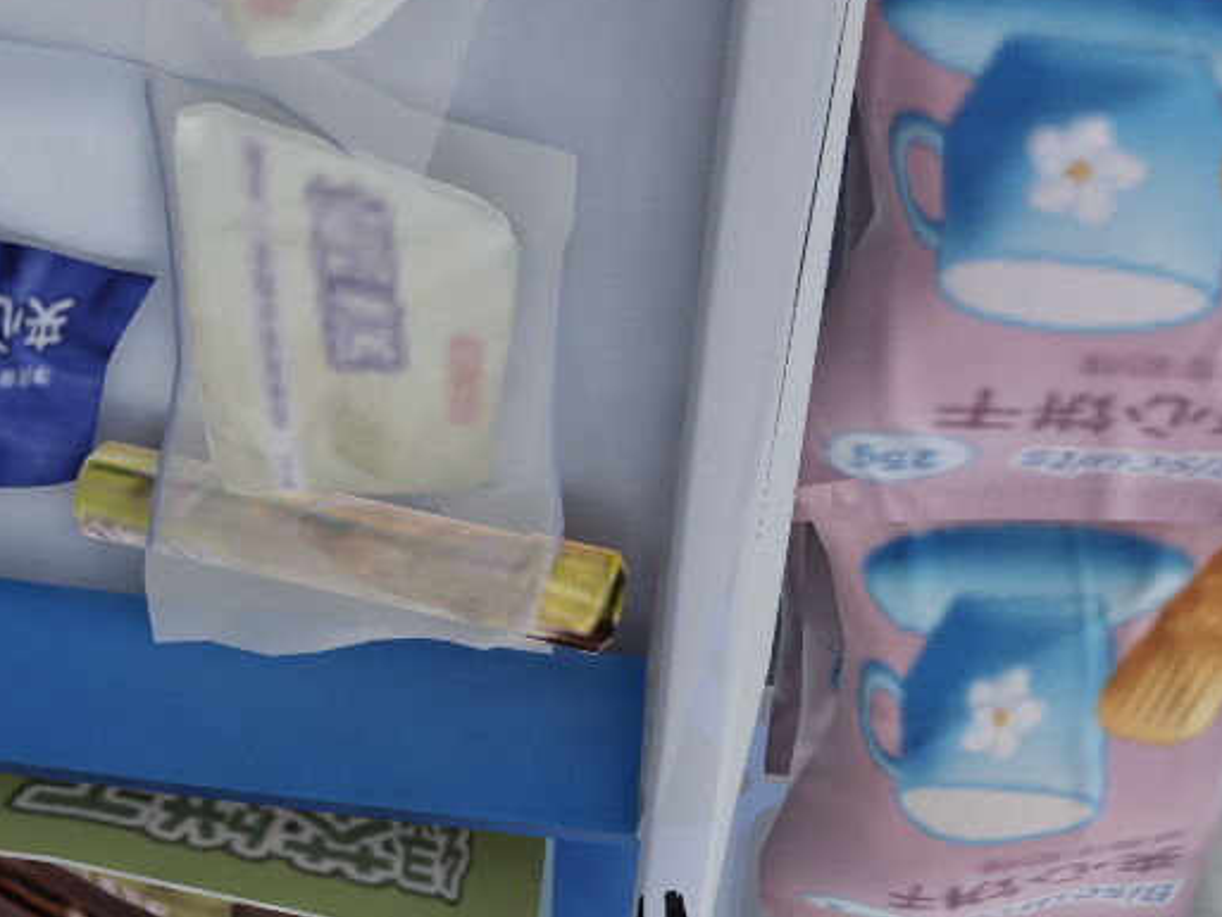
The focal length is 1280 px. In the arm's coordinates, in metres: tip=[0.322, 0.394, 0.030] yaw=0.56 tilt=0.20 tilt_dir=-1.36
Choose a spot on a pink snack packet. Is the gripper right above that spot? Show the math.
Pink snack packet: pixel (1058, 772)
Spot straight below the gripper: (667, 785)
Offset right in the image ≈ 0.063 m
Offset up in the image ≈ -0.031 m
Image right, in the arm's axes = (cos(yaw), sin(yaw)) = (cos(0.56), sin(0.56)) = (0.847, 0.531)
Image up, in the arm's axes = (-sin(yaw), cos(yaw)) = (-0.531, 0.847)
Move = offset right × image right + offset up × image up = 0.063 × (0.847, 0.531) + (-0.031) × (-0.531, 0.847) = (0.070, 0.007) m
Goal = tip + move = (0.322, 0.394) + (0.070, 0.007) = (0.392, 0.401) m
Length of the move = √(0.070² + 0.007²) = 0.070 m
Lined up (within 0.02 m)? 0.070 ≥ 0.02, so no
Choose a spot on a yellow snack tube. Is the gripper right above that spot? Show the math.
Yellow snack tube: pixel (570, 596)
Spot straight below the gripper: (667, 785)
Offset right in the image ≈ -0.027 m
Offset up in the image ≈ -0.063 m (measured parallel to the ground, though from here the point appears above the landing spot)
Image right, in the arm's axes = (cos(yaw), sin(yaw)) = (cos(0.56), sin(0.56)) = (0.847, 0.531)
Image up, in the arm's axes = (-sin(yaw), cos(yaw)) = (-0.531, 0.847)
Move = offset right × image right + offset up × image up = -0.027 × (0.847, 0.531) + (-0.063) × (-0.531, 0.847) = (0.011, -0.068) m
Goal = tip + move = (0.322, 0.394) + (0.011, -0.068) = (0.333, 0.326) m
Length of the move = √(0.011² + (-0.068)²) = 0.069 m
Lined up (within 0.02 m)? 0.069 ≥ 0.02, so no
